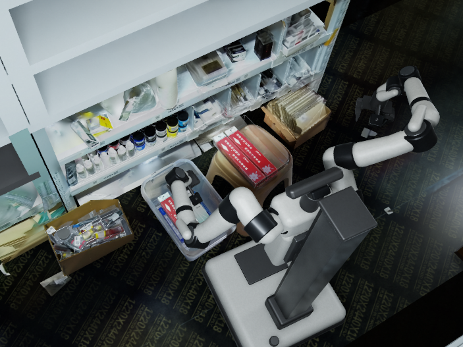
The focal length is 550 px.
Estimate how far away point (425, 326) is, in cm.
249.3
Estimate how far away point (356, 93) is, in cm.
316.0
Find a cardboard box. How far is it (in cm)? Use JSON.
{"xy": [73, 260], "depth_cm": 253.9}
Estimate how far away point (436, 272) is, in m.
2.619
